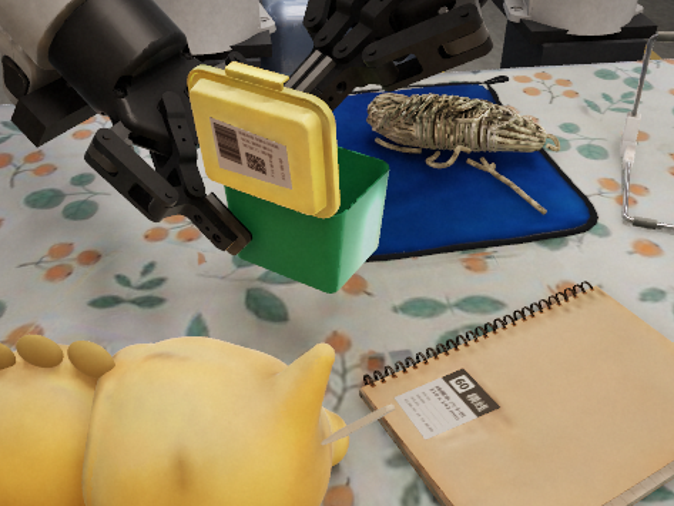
the box near x=299, y=163 z distance from camera = 37.3cm.
the brown spiral notebook near x=602, y=396 depth (from camera) = 47.3cm.
the surface at x=177, y=304 depth from viewpoint = 55.3cm.
viewer distance to the metal rack near x=624, y=148 = 71.9cm.
depth reading for the surface at x=476, y=106 = 68.4cm.
the surface at x=101, y=210 range from camera = 65.2cm.
